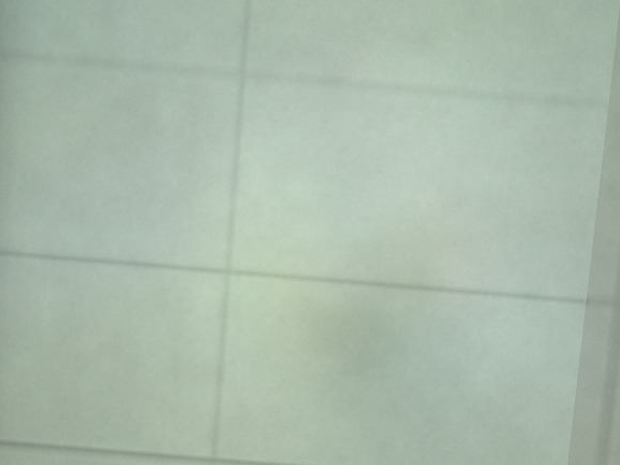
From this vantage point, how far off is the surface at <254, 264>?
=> From where the picture was taken, the surface at <254, 264> is about 2.52 metres away.
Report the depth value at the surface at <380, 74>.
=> The distance from the camera to the surface at <380, 74> is 2.46 metres.
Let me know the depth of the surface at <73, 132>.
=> The camera's distance to the surface at <73, 132> comes out to 2.49 metres.
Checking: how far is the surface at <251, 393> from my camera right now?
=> The surface at <251, 393> sits 2.55 metres from the camera.
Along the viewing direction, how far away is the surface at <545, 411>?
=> The depth of the surface at <545, 411> is 2.55 metres.
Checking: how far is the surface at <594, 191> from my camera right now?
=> The depth of the surface at <594, 191> is 2.49 metres.
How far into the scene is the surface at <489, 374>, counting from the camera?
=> The surface at <489, 374> appears at a camera distance of 2.54 metres.
